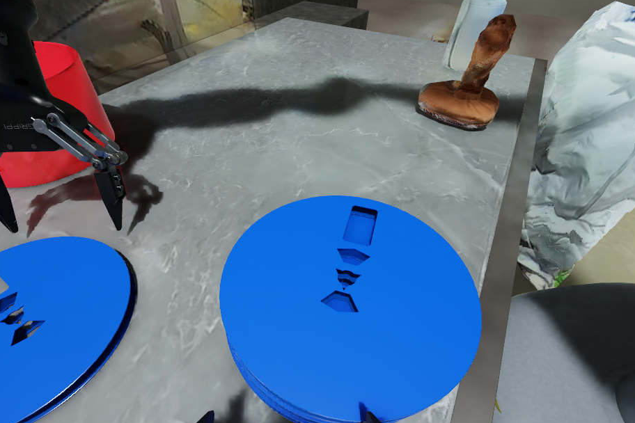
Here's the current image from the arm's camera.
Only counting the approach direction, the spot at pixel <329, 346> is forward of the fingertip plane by 3.7 cm.
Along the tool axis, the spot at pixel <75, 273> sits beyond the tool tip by 13.1 cm.
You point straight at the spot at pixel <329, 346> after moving 2.3 cm to the right and 1.4 cm up.
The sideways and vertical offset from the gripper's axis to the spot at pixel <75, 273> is 20.0 cm to the left and 4.0 cm up.
